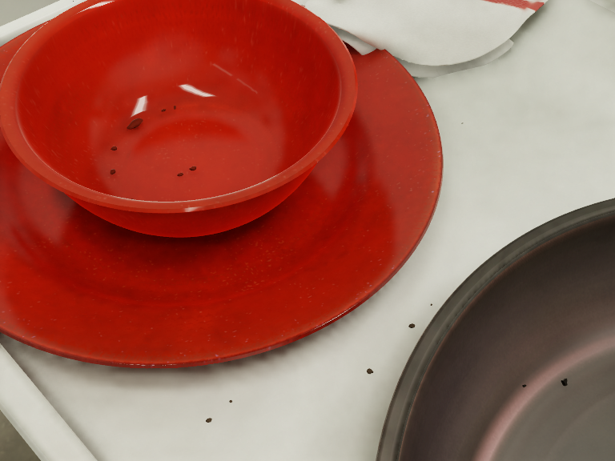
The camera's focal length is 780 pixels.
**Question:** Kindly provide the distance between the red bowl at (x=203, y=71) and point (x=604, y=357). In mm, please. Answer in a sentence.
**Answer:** The distance is about 250 mm.

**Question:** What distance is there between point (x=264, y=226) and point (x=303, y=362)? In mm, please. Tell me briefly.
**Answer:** Looks like 75 mm.

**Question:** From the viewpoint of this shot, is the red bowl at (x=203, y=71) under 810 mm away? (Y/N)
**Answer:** Y

